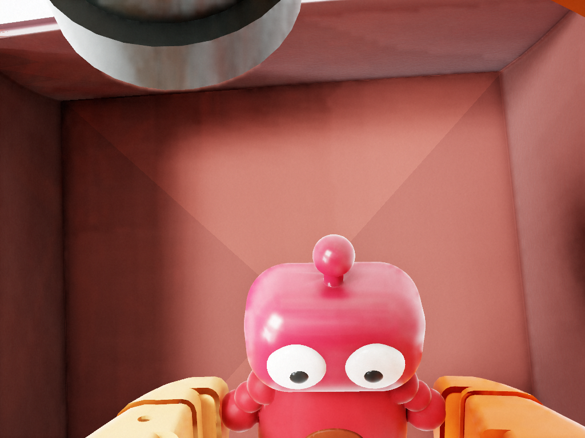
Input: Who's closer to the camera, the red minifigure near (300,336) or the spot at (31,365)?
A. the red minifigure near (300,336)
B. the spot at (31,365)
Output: A
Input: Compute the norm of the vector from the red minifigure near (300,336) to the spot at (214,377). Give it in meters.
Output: 0.024 meters
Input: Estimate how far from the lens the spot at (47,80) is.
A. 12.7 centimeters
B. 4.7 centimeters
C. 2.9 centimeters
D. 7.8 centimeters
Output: A
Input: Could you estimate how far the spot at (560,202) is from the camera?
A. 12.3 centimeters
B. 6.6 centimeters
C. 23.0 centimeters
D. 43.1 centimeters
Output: A
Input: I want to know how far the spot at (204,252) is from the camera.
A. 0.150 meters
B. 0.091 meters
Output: A
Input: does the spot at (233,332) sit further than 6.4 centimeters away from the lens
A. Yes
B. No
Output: A
